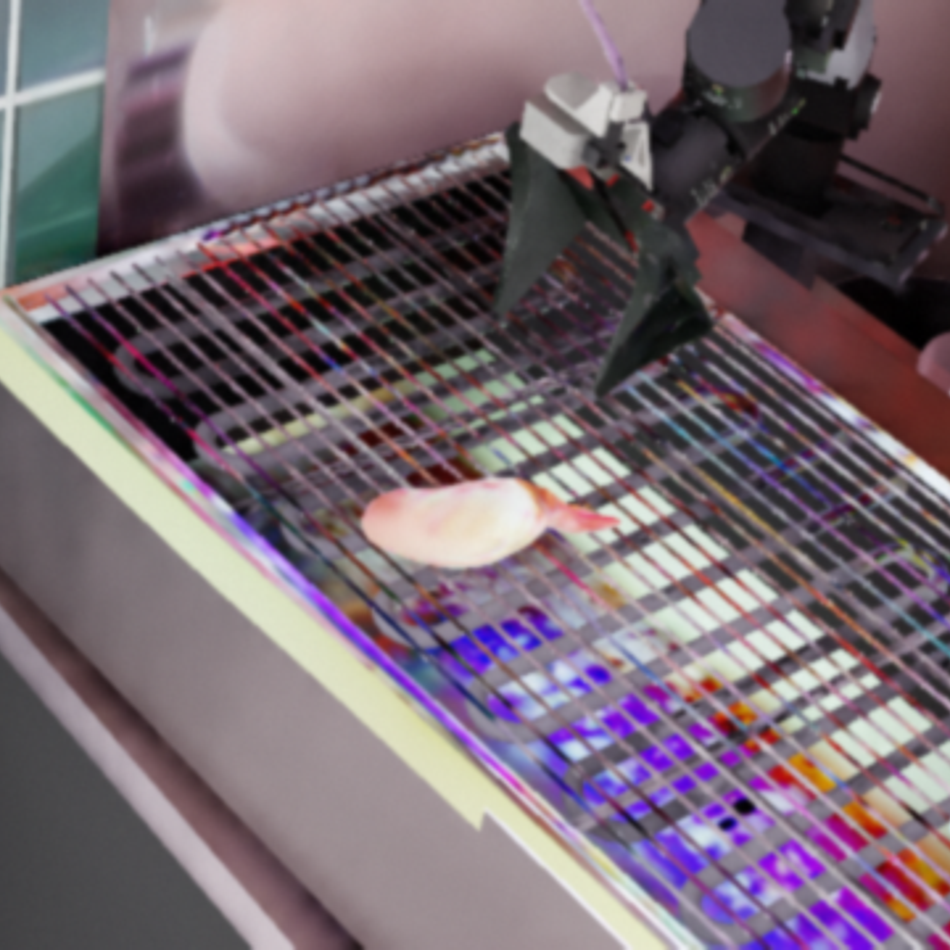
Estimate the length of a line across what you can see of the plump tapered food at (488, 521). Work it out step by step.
True size ≈ 13.6 cm
Endpoints: (367, 536), (590, 509)
Apparent size = sqrt((590 - 367)^2 + (536 - 509)^2) = 225 px
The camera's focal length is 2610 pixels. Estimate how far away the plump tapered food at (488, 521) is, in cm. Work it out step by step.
Depth = focal length * true size / apparent size = 2610 * 13.6 / 225 = 157.8 cm
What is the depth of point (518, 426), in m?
1.650
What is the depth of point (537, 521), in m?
1.502
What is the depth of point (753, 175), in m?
2.033
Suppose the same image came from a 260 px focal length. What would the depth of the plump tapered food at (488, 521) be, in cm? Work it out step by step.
Depth = focal length * true size / apparent size = 260 * 13.6 / 225 = 15.7 cm
